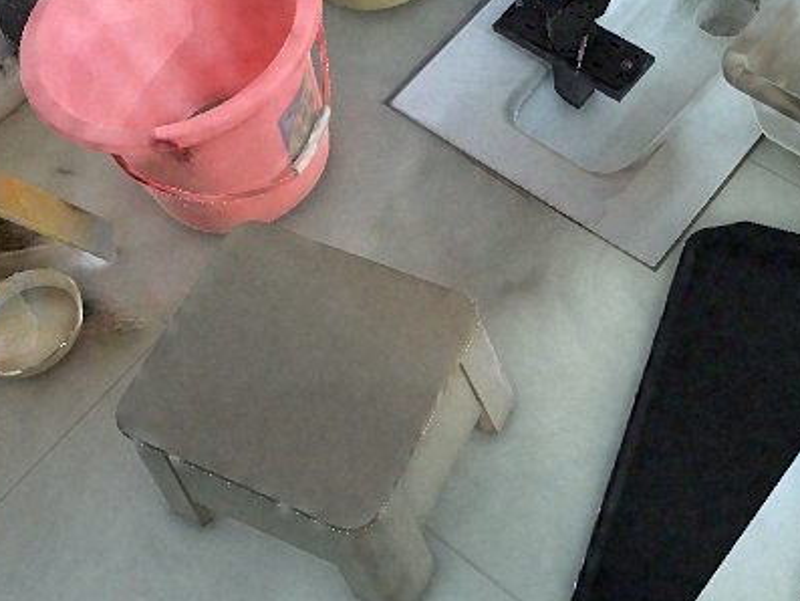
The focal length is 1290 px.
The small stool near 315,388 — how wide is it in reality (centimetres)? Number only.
33
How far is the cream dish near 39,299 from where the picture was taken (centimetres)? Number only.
161
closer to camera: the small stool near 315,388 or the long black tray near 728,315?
small stool
